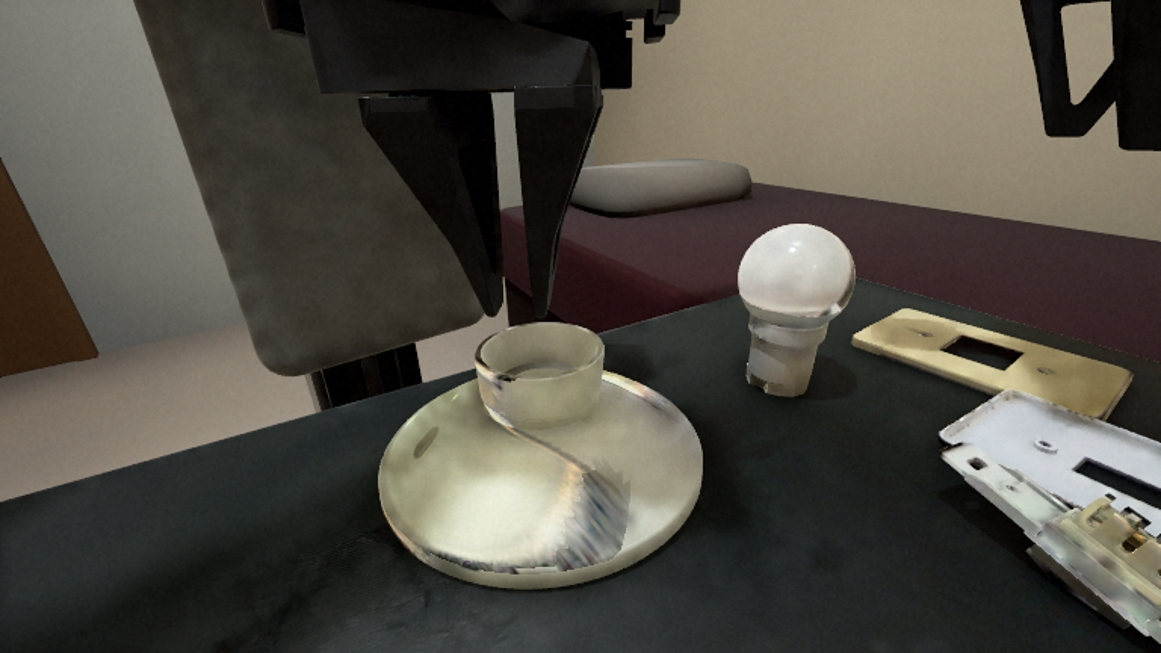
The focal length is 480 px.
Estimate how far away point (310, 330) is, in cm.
31.5
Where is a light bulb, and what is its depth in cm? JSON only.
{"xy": [789, 274], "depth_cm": 23.6}
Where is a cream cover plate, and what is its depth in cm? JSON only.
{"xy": [1069, 390], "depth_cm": 25.8}
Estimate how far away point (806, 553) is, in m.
0.177
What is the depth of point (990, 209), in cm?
144.4
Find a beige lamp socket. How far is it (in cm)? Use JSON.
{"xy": [794, 351], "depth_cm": 25.5}
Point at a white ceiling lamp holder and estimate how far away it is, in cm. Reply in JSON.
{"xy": [529, 469], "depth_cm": 17.9}
